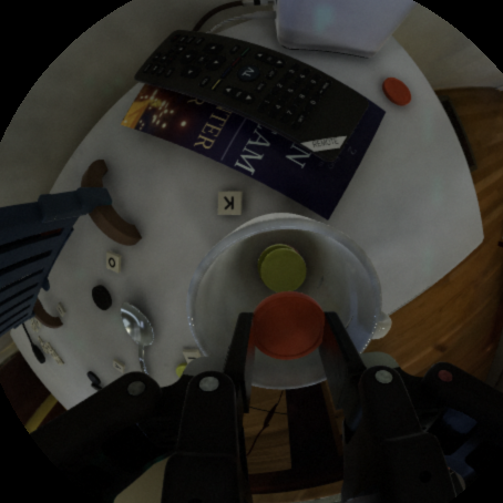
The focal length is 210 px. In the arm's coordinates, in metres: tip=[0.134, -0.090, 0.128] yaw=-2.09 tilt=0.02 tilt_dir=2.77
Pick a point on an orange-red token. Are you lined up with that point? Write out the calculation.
Orange-red token: at (393, 86)
Spot straight below the gripper: (281, 281)
Offset right in the image: about 0.110 m
Offset up in the image: about 0.184 m
Image right, in the arm's axes = (cos(yaw), sin(yaw)) = (cos(-2.09), sin(-2.09)) = (-0.496, -0.868)
Image up, in the arm's axes = (-sin(yaw), cos(yaw)) = (0.868, -0.496)
Move = offset right * image right + offset up * image up = 0.110 * (-0.496, -0.868) + 0.184 * (0.868, -0.496) = (0.105, -0.187) m
Target = tip + move = (0.134, -0.090) + (0.105, -0.187) = (0.239, -0.277) m
Length of the move = sqrt(0.105^2 + (-0.187)^2) = 0.214 m
Lined up (within 0.02 m)? 0.214 >= 0.02, so no
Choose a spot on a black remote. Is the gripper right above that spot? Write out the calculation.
Black remote: at (324, 116)
Spot straight below the gripper: (281, 281)
Offset right in the image: about 0.023 m
Offset up in the image: about 0.107 m
Image right, in the arm's axes = (cos(yaw), sin(yaw)) = (cos(-2.09), sin(-2.09)) = (-0.496, -0.868)
Image up, in the arm's axes = (-sin(yaw), cos(yaw)) = (0.868, -0.496)
Move = offset right * image right + offset up * image up = 0.023 * (-0.496, -0.868) + 0.107 * (0.868, -0.496) = (0.081, -0.073) m
Target = tip + move = (0.134, -0.090) + (0.081, -0.073) = (0.215, -0.163) m
Length of the move = sqrt(0.081^2 + (-0.073)^2) = 0.109 m
Lined up (within 0.02 m)? 0.109 >= 0.02, so no
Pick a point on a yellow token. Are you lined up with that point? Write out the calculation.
Yellow token: at (275, 267)
Spot straight below the gripper: (281, 281)
Offset right in the image: about -0.005 m
Offset up in the image: about 0.010 m
Image right, in the arm's axes = (cos(yaw), sin(yaw)) = (cos(-2.09), sin(-2.09)) = (-0.496, -0.868)
Image up, in the arm's axes = (-sin(yaw), cos(yaw)) = (0.868, -0.496)
Move = offset right * image right + offset up * image up = -0.005 * (-0.496, -0.868) + 0.010 * (0.868, -0.496) = (0.011, -0.001) m
Target = tip + move = (0.134, -0.090) + (0.011, -0.001) = (0.145, -0.091) m
Length of the move = sqrt(0.011^2 + (-0.001)^2) = 0.011 m
Lined up (within 0.02 m)? 0.011 < 0.02, so yes
